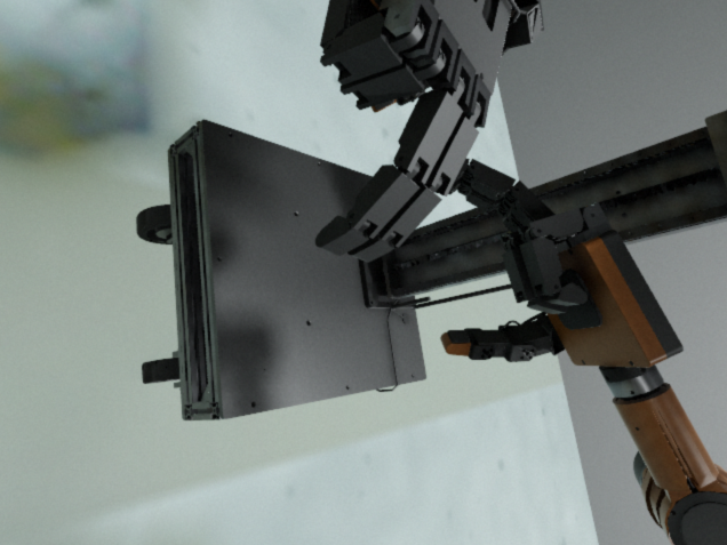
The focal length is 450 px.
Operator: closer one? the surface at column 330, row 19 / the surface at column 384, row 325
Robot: The surface at column 330, row 19.
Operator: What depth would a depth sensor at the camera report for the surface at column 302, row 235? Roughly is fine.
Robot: 94 cm.
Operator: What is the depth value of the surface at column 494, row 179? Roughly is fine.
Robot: 49 cm.
